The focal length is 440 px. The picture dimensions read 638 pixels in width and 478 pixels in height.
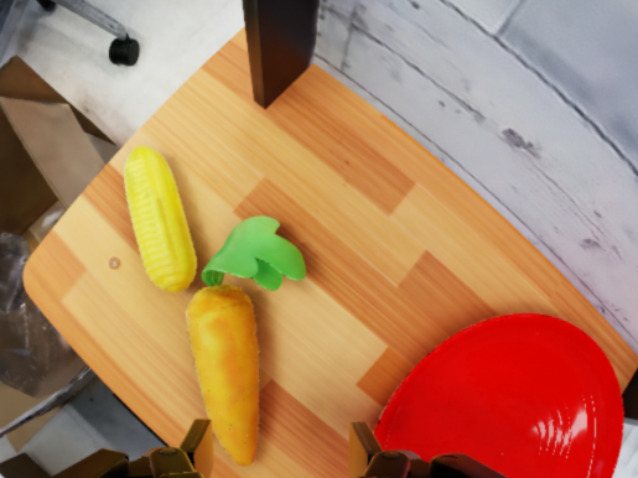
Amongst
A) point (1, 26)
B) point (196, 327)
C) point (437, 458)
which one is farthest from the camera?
point (1, 26)

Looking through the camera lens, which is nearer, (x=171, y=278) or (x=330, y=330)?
(x=171, y=278)

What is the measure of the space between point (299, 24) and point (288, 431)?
233 millimetres

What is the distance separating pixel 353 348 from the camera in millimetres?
252

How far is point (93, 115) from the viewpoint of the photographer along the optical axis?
866mm

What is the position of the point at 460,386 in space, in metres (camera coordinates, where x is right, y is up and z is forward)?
(0.087, -0.091, 0.248)

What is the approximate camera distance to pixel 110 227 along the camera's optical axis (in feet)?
0.840

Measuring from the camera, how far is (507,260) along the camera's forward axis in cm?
26.5

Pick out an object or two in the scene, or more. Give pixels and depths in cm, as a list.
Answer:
- toy vegetable [228,328]: 21.5 cm
- yellow corn [164,248]: 22.4 cm

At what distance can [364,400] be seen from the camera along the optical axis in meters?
0.248

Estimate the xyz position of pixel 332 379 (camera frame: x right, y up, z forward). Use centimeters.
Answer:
(0.9, -8.3, 24.9)

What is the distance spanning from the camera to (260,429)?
242 millimetres

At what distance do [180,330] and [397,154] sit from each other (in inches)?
6.83

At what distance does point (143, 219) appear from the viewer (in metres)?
0.227

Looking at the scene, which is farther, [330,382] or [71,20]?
[71,20]

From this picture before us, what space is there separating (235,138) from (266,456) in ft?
0.653

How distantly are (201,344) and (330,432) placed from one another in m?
0.096

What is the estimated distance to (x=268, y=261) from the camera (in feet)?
0.718
